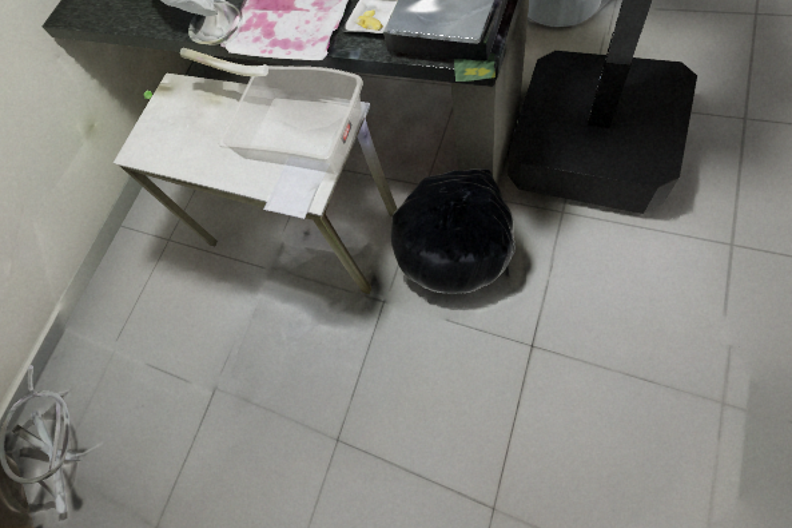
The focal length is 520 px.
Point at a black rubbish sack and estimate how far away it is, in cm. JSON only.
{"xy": [476, 243], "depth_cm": 184.6}
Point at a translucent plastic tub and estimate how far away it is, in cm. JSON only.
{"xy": [322, 100], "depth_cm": 178.9}
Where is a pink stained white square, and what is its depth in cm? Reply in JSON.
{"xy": [310, 10], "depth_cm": 176.0}
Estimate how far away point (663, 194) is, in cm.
197.1
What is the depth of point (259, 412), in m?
2.17
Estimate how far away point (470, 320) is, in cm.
210.8
